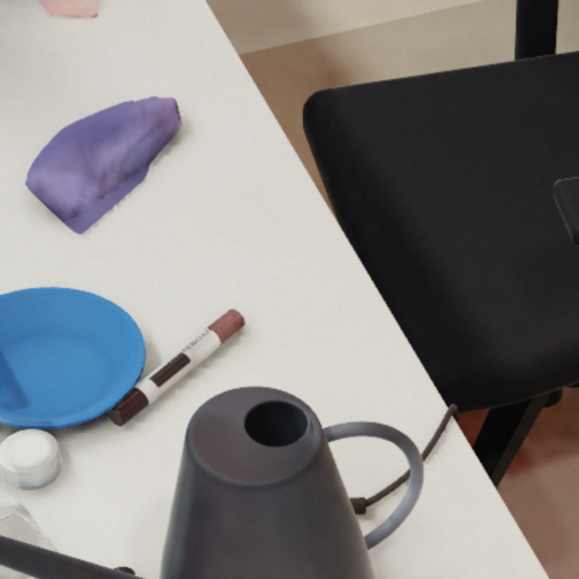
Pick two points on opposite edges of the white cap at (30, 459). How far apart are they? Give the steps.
True size ≈ 4.7 cm
Edges: (30, 428), (30, 490)
Size in the image = 490 - 428 = 62 px
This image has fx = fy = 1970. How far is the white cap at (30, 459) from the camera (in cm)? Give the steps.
Depth = focal length × true size / size in the image = 1970 × 4.7 / 62 = 149.3 cm
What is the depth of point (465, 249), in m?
2.158
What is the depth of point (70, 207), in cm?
164.2
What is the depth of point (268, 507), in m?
1.222
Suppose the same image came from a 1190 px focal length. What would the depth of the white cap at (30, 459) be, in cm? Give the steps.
Depth = focal length × true size / size in the image = 1190 × 4.7 / 62 = 90.2 cm
